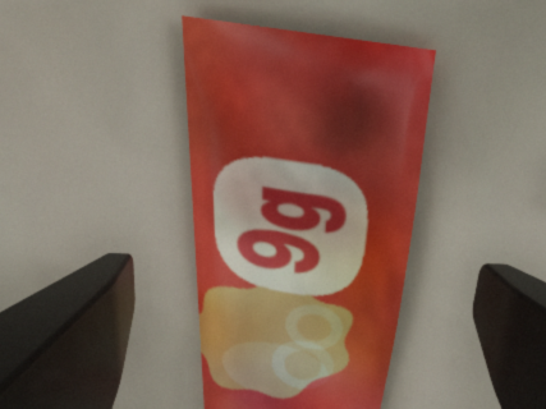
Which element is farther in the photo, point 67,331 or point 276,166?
point 276,166

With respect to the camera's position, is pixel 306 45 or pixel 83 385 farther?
pixel 306 45

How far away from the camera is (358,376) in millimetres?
132

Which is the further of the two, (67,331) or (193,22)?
(193,22)

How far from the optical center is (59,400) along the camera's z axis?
7.7cm

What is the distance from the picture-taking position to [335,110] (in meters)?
0.116

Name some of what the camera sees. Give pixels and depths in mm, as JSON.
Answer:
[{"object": "red condiment packet", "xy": [290, 289], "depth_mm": 124}]

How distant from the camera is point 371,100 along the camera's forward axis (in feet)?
0.384

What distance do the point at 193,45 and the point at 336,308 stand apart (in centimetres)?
5.6

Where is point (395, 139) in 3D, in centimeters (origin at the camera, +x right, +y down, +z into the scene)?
(2.2, -1.2, 11.9)

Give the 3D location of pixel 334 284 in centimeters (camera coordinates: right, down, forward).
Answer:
(1.2, 1.5, 12.3)

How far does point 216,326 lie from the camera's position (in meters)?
0.130

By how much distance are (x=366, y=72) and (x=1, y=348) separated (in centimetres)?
7.6

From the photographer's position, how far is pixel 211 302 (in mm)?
129

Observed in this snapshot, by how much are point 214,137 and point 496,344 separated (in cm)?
5.9

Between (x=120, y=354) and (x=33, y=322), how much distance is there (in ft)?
0.081

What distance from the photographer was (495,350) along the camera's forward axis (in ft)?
0.337

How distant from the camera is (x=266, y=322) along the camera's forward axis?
5.01 inches
